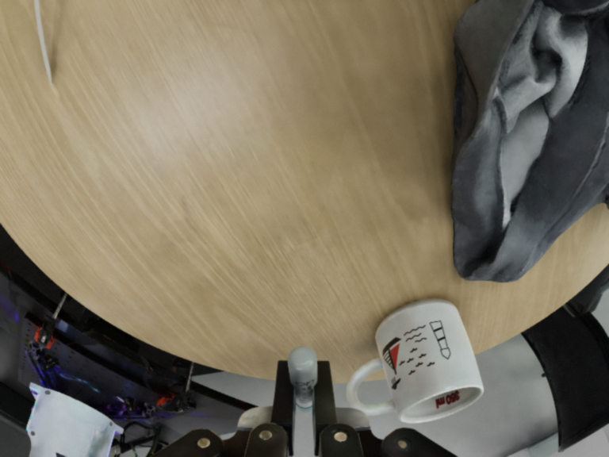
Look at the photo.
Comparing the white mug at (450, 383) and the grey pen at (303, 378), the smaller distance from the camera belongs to the grey pen.
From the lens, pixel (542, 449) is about 25.5 in away.
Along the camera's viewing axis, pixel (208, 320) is 11.8 in out.
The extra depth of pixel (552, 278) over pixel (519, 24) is 8.2 in.
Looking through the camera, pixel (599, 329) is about 19.2 in away.
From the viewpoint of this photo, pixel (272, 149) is 7.7 in away.
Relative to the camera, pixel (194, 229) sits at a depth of 9.1 in.
